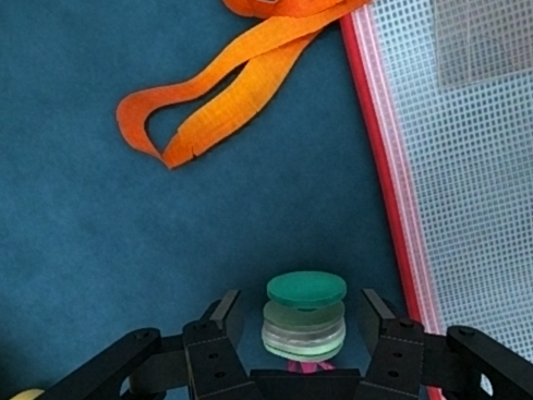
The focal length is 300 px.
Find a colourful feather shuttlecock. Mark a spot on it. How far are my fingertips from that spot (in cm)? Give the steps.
Where the fingertips would meet: pixel (300, 310), depth ≈ 15.1 cm
Colourful feather shuttlecock: pixel (290, 314), depth ≈ 13.7 cm
Forward = object depth - fingertip depth = 13.7 - 15.1 = -1.4 cm
Right of the fingertips ≈ -0.5 cm
Down from the fingertips ≈ -0.1 cm
Straight-line distance = √(forward² + right² + down²) = √((-1.4)² + (-0.5)² + (-0.1)²) = 1.5 cm
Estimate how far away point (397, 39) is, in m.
0.136
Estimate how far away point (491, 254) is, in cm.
15.5
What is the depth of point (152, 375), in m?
0.099
